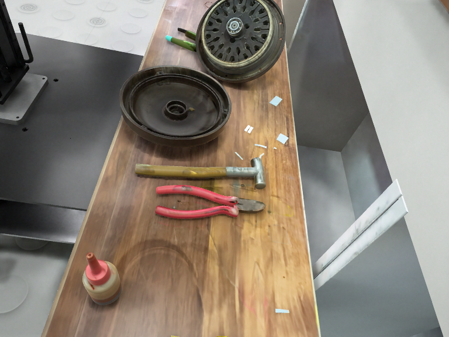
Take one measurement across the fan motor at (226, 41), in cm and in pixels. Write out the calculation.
Real size ~ 21.0 cm
Endpoints: (195, 41), (285, 41)
Apparent size = 285 - 195 = 90 px
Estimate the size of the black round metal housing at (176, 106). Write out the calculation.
Real size ~ 20.1 cm
Endpoints: (120, 106), (231, 106)
Apparent size = 231 - 120 = 111 px
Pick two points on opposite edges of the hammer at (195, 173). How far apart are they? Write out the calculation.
Real size ~ 22.3 cm
Endpoints: (135, 173), (264, 173)
Apparent size = 264 - 135 = 129 px
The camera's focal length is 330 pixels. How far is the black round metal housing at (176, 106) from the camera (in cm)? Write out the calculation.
Depth = focal length * real size / apparent size = 330 * 20.1 / 111 = 59.8 cm
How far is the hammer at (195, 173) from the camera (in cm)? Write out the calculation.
Depth = focal length * real size / apparent size = 330 * 22.3 / 129 = 57.0 cm
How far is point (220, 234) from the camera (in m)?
0.51
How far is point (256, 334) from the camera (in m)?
0.43
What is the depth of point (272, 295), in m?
0.47
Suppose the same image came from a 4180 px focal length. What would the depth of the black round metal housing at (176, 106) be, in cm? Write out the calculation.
Depth = focal length * real size / apparent size = 4180 * 20.1 / 111 = 756.9 cm
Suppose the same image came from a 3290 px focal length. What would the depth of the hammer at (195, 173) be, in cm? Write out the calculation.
Depth = focal length * real size / apparent size = 3290 * 22.3 / 129 = 568.7 cm
